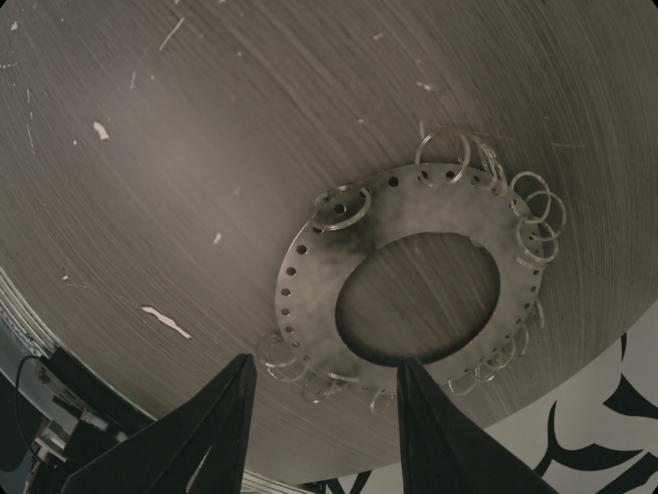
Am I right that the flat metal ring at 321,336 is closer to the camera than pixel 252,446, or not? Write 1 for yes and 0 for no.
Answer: 1
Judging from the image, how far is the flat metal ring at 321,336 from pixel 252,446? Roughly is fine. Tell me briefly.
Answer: Roughly 19 cm.
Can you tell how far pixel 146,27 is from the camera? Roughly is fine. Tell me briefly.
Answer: 7 cm from the camera.
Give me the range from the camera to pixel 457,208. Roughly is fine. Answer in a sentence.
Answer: It's roughly 10 cm from the lens.
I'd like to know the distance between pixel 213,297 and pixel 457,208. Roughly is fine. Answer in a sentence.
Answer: I'd say 12 cm.
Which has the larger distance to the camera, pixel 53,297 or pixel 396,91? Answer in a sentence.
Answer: I think pixel 53,297.
